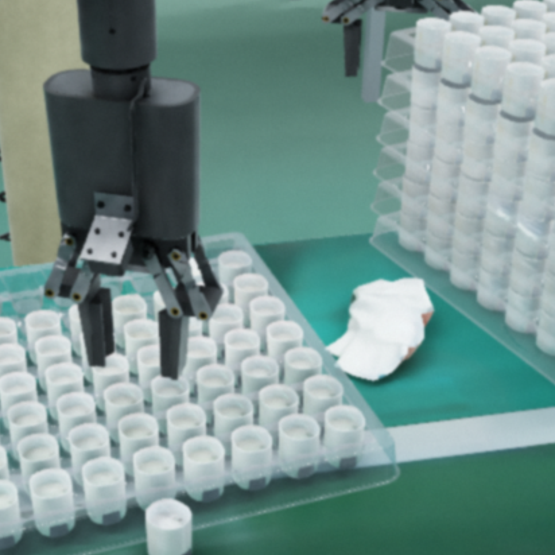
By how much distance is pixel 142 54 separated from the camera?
28.22 inches

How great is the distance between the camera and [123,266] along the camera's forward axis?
0.757 metres

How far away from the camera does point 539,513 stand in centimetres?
83.6

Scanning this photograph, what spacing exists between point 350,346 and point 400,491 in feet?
0.561

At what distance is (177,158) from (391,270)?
418 mm

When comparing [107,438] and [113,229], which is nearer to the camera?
[113,229]

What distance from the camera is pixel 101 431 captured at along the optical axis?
2.771 ft

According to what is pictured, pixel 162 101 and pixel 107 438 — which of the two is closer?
pixel 162 101

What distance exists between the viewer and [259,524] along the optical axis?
2.687ft

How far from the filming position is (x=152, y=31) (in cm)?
71.9

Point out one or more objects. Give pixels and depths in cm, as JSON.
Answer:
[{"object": "white crumpled cloth", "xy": [407, 309], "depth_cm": 100.8}]

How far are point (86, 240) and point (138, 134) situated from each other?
0.077 m

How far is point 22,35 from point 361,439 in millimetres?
641

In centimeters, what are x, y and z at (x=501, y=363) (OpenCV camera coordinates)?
(18.5, 7.1, 99.3)

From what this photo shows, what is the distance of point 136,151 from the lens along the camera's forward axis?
0.741 m

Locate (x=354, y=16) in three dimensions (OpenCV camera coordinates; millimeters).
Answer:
(77, -260, 1214)

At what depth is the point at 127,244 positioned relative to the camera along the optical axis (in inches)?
29.70
